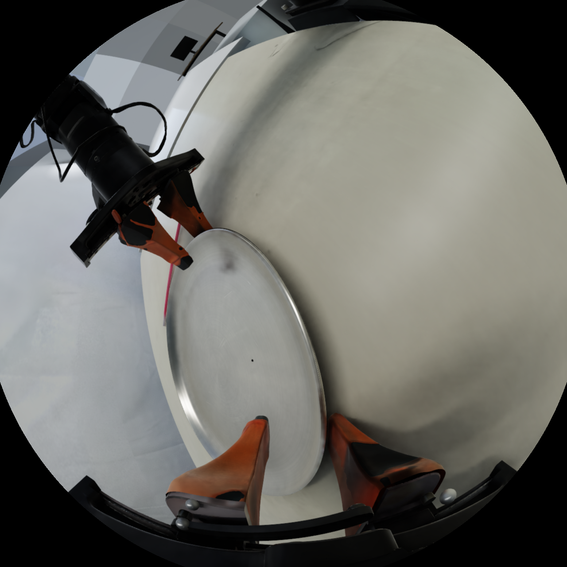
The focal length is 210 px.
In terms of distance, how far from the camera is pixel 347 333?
97mm

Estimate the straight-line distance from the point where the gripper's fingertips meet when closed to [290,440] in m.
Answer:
0.034

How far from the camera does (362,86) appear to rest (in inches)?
3.27

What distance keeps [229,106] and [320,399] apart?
33.9 cm

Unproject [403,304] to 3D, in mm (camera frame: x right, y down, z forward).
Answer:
(51, 9, 78)

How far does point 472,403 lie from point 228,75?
1.695ft

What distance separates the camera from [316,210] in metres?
0.111

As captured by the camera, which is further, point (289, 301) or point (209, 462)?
point (289, 301)

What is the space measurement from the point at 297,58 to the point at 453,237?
0.750 ft

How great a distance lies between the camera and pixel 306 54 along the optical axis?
113 mm

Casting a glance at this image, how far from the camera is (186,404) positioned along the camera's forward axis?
0.766ft

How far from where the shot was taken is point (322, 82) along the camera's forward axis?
104mm

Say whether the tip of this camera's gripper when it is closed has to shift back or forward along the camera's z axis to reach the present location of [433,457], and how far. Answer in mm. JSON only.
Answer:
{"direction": "back", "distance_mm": 42}

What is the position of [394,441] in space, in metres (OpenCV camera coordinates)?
(0.056, 0.079, 0.072)

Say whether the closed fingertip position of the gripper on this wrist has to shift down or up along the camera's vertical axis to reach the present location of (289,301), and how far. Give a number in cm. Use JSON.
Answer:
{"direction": "up", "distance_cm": 7.3}

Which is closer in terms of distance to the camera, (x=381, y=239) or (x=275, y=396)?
(x=381, y=239)

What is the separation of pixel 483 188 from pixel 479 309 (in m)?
0.050

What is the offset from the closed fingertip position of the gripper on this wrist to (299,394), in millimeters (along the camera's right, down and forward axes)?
(2, -15, 15)

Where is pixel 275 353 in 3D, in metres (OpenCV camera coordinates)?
(-0.005, 0.045, 0.128)

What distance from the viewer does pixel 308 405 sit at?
0.107 metres

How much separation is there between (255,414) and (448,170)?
0.653 feet

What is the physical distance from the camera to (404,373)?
0.075 m

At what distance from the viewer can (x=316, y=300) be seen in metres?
0.110

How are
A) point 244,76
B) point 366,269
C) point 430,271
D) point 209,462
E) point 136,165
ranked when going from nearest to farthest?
1. point 209,462
2. point 430,271
3. point 366,269
4. point 136,165
5. point 244,76

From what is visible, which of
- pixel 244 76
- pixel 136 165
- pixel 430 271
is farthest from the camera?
pixel 244 76

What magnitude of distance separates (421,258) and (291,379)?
3.88 inches

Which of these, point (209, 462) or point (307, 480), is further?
point (307, 480)
